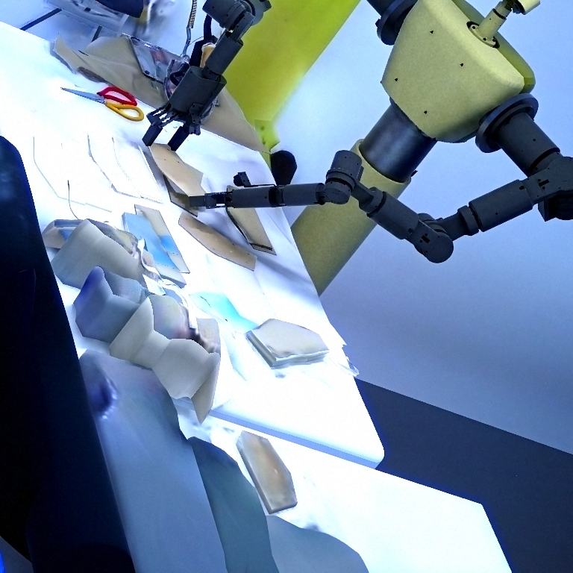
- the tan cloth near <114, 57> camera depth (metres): 5.23
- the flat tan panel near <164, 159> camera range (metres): 4.87
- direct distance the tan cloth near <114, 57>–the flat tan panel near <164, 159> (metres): 0.46
